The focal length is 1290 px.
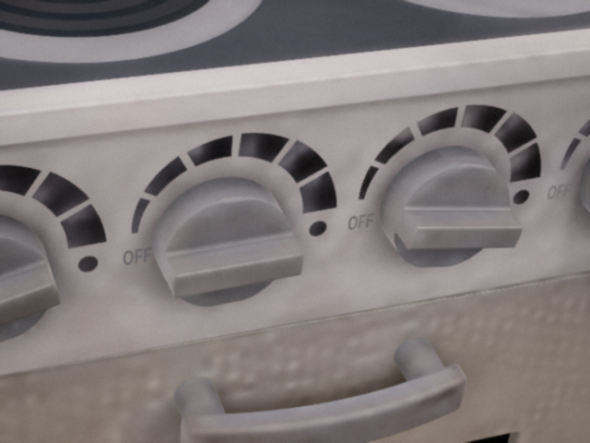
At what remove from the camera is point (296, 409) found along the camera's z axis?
409 mm

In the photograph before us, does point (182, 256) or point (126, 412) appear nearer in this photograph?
point (182, 256)

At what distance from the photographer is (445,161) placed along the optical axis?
383mm

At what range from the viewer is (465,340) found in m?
0.454

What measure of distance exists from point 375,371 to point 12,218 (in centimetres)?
15.3

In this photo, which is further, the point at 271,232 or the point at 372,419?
the point at 372,419

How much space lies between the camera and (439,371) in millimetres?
430

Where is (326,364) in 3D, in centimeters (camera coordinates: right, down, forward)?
(1.1, 4.8, 43.6)

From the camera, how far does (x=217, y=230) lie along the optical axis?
36.2 cm

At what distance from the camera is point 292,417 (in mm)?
406

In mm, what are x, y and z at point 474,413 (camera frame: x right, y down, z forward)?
(67, 72, 481)

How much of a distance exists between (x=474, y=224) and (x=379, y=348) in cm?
7.4

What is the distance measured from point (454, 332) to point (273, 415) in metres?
0.079

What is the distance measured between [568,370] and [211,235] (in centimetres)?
18.3

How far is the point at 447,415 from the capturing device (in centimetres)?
47.6

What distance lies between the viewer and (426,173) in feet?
1.252

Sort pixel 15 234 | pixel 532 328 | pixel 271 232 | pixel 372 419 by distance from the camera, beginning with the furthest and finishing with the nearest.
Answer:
pixel 532 328
pixel 372 419
pixel 271 232
pixel 15 234
